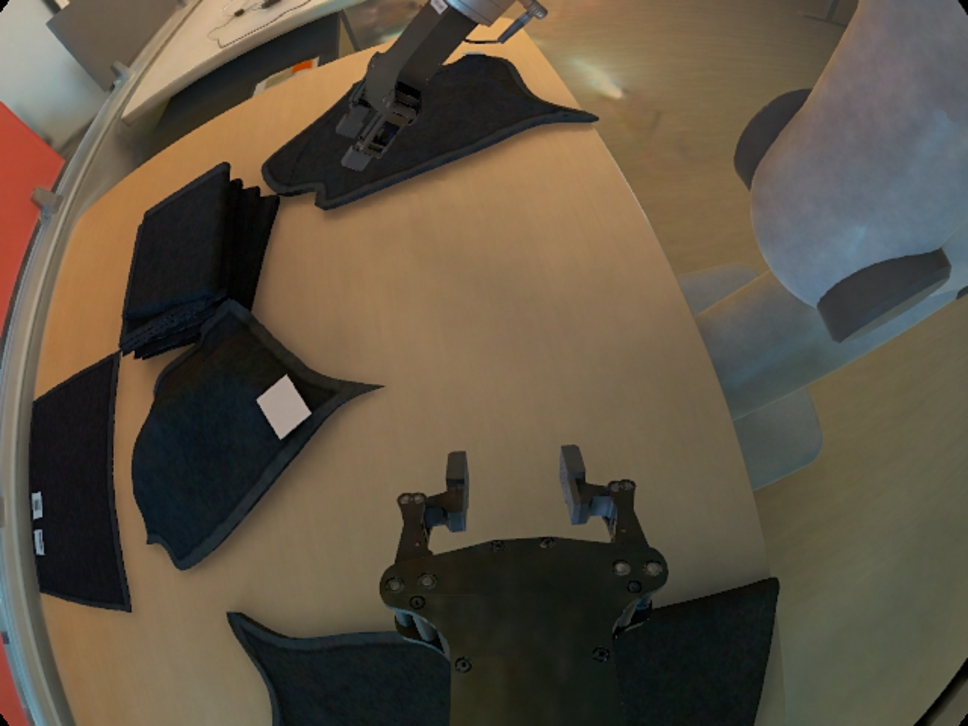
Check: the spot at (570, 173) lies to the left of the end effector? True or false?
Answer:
False.
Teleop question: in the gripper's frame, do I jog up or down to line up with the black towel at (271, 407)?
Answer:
down
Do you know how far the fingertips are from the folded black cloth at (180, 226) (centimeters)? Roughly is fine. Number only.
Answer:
40
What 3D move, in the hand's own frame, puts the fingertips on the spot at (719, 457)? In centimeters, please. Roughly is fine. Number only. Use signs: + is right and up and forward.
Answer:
(16, -5, 6)
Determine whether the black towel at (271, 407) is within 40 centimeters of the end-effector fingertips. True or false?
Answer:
True.
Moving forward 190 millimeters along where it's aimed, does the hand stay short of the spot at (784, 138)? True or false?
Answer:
False.
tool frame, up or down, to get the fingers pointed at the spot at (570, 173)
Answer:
up
